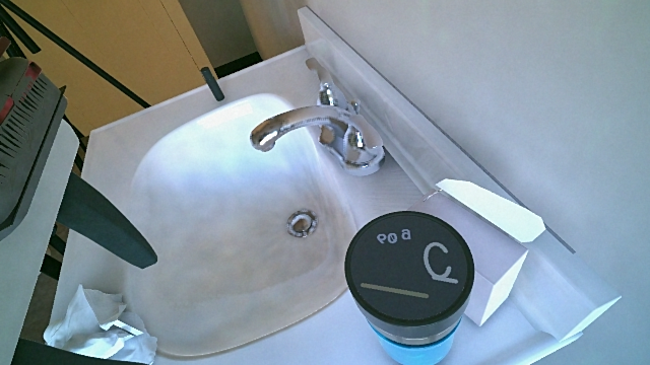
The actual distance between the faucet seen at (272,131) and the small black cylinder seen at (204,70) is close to 25.0 centimetres.
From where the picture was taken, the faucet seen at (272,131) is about 40.0 centimetres away.
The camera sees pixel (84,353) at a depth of 30.7 centimetres.
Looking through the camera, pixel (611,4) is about 15.1 centimetres away.
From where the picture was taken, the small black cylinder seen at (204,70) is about 56.2 centimetres away.
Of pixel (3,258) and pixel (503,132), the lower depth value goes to pixel (3,258).
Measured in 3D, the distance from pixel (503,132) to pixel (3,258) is 31.2 centimetres.
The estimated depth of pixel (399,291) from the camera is 18.9 centimetres.
